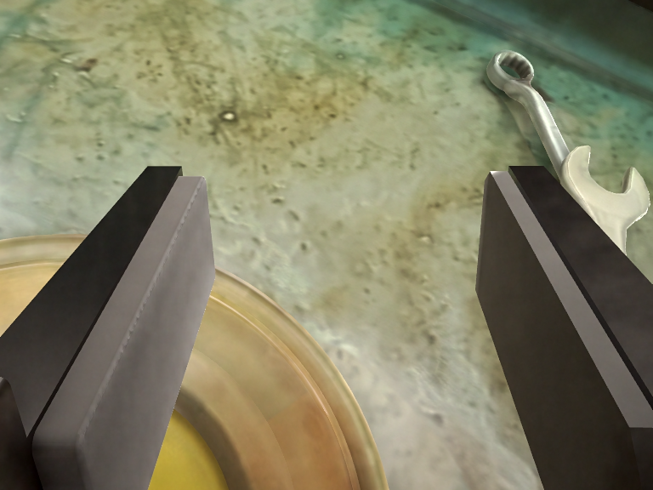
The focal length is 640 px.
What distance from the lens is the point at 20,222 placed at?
31.4 cm

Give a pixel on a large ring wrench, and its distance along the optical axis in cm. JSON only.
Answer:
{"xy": [542, 118], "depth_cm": 43.8}

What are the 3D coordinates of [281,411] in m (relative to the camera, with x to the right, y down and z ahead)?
(-0.019, 0.068, 0.263)

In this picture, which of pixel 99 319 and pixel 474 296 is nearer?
pixel 99 319

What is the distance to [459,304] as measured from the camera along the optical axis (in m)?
0.35

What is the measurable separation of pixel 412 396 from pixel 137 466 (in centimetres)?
27.7

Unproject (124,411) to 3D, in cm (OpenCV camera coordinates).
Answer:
(-1.5, 1.2, 4.7)

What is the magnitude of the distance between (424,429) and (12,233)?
21.9cm

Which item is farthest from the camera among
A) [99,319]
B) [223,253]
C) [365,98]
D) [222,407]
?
[365,98]

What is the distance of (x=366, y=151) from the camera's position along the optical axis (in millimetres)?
404

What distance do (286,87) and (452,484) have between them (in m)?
0.26

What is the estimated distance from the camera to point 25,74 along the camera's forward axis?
0.37 metres

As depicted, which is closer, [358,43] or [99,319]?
[99,319]

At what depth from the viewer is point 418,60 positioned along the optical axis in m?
0.47

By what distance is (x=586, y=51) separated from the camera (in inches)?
20.59

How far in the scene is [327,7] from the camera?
18.95 inches

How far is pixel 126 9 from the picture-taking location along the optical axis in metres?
0.42

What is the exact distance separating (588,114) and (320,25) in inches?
8.39
